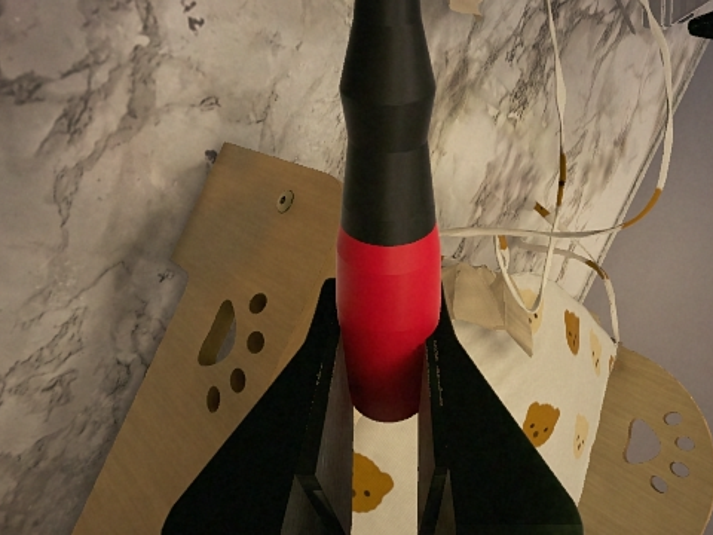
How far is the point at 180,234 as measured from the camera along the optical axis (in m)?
0.369

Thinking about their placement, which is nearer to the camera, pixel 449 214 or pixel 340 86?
pixel 340 86

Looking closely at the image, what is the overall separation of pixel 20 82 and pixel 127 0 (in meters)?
0.072

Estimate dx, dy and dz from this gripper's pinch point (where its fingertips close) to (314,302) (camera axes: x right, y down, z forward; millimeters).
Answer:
(-29, 2, 100)

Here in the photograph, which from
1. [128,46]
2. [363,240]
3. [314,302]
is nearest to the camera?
[363,240]

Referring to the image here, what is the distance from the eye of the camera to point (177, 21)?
0.329 m

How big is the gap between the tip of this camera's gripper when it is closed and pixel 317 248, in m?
0.110

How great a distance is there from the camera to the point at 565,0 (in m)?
0.535

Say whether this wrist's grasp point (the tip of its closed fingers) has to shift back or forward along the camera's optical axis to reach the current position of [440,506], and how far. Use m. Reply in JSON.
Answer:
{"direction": "back", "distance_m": 0.039}

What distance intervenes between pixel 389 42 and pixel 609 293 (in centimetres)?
51.4

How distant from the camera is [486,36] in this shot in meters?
0.483

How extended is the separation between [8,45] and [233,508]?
0.290 metres

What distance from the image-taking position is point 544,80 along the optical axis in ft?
1.815

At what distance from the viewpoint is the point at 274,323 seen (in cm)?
26.8

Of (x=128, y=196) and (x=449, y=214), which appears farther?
(x=449, y=214)

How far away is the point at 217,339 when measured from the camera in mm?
312

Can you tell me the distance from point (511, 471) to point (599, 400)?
0.399 metres

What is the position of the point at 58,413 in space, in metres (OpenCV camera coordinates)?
(-0.188, 0.093, 0.358)

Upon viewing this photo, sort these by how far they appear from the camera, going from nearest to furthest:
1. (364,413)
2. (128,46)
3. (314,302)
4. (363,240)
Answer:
1. (363,240)
2. (364,413)
3. (314,302)
4. (128,46)

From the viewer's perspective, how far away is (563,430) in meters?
0.363

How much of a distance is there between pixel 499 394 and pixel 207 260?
19.5 cm

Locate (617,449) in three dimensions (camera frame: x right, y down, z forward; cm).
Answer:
(29.2, 20.4, 57.5)

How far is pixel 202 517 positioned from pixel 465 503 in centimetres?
4.6

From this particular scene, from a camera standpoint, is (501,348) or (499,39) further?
(499,39)

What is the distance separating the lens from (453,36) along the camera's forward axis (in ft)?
1.509

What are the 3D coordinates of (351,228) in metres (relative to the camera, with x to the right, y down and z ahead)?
(-0.001, -0.008, 0.112)

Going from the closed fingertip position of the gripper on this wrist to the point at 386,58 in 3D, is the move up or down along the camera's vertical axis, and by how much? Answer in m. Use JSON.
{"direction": "up", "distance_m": 0.050}
